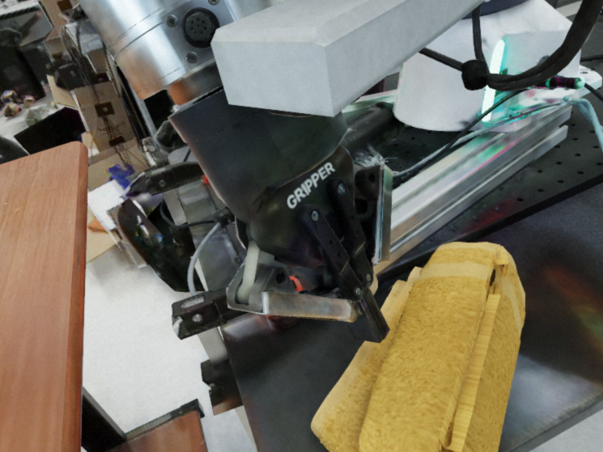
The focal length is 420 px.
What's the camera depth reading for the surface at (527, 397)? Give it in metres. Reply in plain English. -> Seen from the camera, the surface at (527, 397) lies at a depth of 0.268 m.
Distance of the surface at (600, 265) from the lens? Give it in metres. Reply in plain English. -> The depth of the surface at (600, 265) is 0.339 m.
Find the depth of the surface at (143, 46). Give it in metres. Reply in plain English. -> As far as I can tell, the surface at (143, 46) is 0.156 m from the camera.
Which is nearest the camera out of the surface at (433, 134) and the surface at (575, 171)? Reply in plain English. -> Weighing the surface at (433, 134) against the surface at (575, 171) for camera distance, the nearer is the surface at (575, 171).
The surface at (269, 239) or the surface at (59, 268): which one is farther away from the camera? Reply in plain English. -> Comparing the surface at (269, 239) with the surface at (59, 268), the object at greater depth is the surface at (59, 268).
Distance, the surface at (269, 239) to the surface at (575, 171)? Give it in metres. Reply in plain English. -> The estimated distance from the surface at (575, 171) to the surface at (269, 239) is 0.376 m.
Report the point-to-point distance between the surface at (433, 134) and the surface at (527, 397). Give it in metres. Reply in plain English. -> Taking depth into account, the surface at (433, 134) and the surface at (527, 397) are 0.356 m apart.
